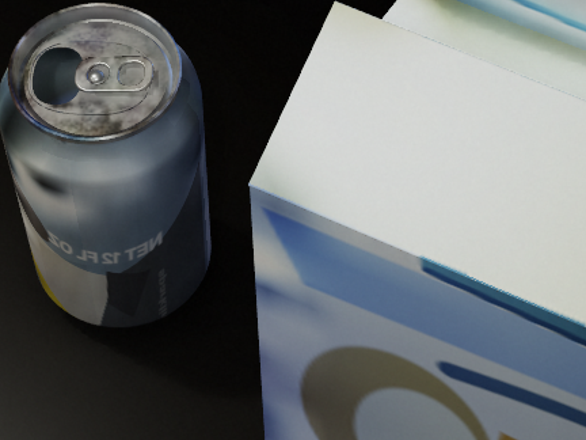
In this photo, does the surface at (19, 169) lie less than 800 millimetres from the point the shot was taken from? (Y/N) Y.
In this photo, does the surface at (121, 44) lie less than 300 millimetres from the point the shot was taken from? (Y/N) N.
In this photo, does the surface at (174, 57) lie less than 400 millimetres from the point the shot was taken from? (Y/N) N.
In this photo, does the surface at (493, 435) lie less than 200 millimetres from the point the shot was taken from? (Y/N) N.
In this photo, does the surface at (585, 95) lie less than 300 millimetres from the point the shot was taken from? (Y/N) Y.
In this photo, does the surface at (495, 368) lie less than 200 millimetres from the point the shot was taken from? (Y/N) N.
